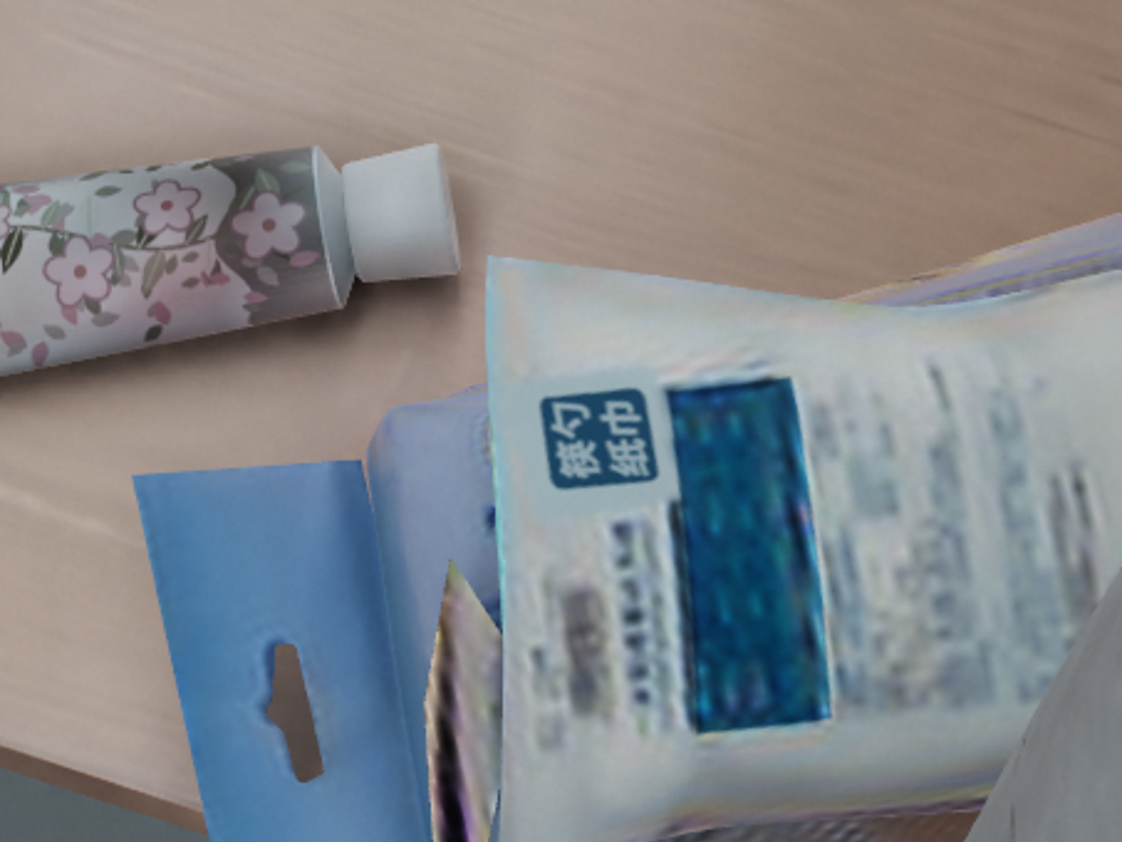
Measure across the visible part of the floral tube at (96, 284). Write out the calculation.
Actual size ~ 3.9 cm
Edge pixels: (78, 173), (108, 353)
Size in pixels = sqrt((108 - 78)**2 + (353 - 173)**2) = 182 px
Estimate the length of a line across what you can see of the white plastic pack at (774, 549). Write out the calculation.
Actual size ~ 9.7 cm
Edge pixels: (768, 824), (780, 292)
Size in pixels = sqrt((780 - 768)**2 + (824 - 292)**2) = 532 px
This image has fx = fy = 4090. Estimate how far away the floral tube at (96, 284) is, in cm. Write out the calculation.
Depth = focal length * actual size / size in pixels = 4090 * 3.9 / 182 = 87.6 cm
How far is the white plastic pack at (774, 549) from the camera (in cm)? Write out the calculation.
Depth = focal length * actual size / size in pixels = 4090 * 9.7 / 532 = 74.6 cm
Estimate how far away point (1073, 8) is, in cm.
90.3
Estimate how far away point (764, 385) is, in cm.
73.2
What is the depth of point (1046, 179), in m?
0.891
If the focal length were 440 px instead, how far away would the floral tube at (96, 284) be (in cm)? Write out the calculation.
Depth = focal length * actual size / size in pixels = 440 * 3.9 / 182 = 9.4 cm
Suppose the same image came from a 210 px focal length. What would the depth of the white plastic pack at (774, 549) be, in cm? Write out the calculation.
Depth = focal length * actual size / size in pixels = 210 * 9.7 / 532 = 3.8 cm
